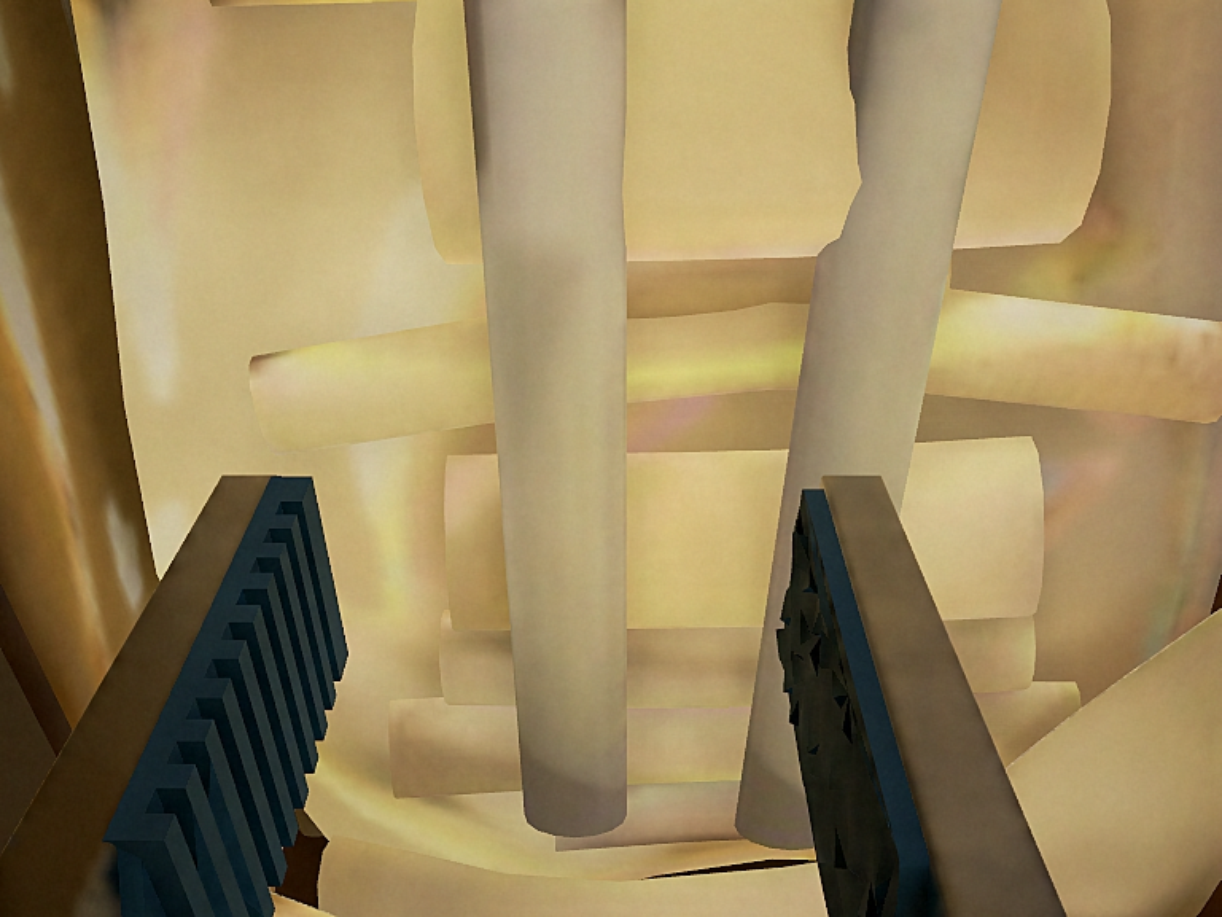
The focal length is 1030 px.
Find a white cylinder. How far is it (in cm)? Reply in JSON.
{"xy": [560, 564], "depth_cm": 13.6}
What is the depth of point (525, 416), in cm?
12.5
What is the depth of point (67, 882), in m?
0.064
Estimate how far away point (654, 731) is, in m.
0.176
